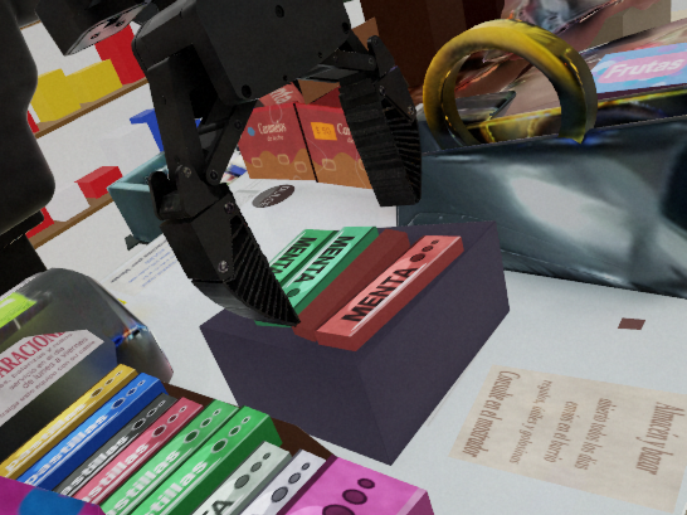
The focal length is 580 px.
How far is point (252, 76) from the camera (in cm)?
23.5
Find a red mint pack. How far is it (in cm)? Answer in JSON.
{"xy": [380, 299], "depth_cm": 28.9}
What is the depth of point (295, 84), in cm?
53.7
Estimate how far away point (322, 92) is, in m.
0.542
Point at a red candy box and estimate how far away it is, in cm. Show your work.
Position in the image: (282, 152)
Edge pixels: (264, 107), (280, 179)
Apparent size = sqrt((280 - 264)**2 + (179 - 107)**2) = 74 px
Real size ~ 7.9 cm
Distance from the camera = focal length * real size / apparent size = 580 * 7.9 / 74 = 61.9 cm
